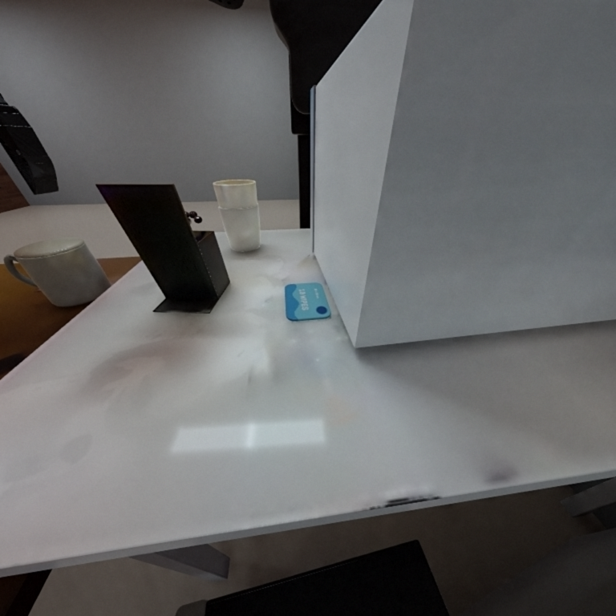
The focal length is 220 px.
[INFO] nearer to lens (the dark open box at (138, 211) / the surface at (423, 122)): The surface at (423, 122)
[INFO] nearer to lens (the blue sachet at (297, 294) / the off-white cup at (241, 196)): The blue sachet
[INFO] nearer to lens (the off-white mug at (78, 281) / the surface at (76, 507)): The surface at (76, 507)
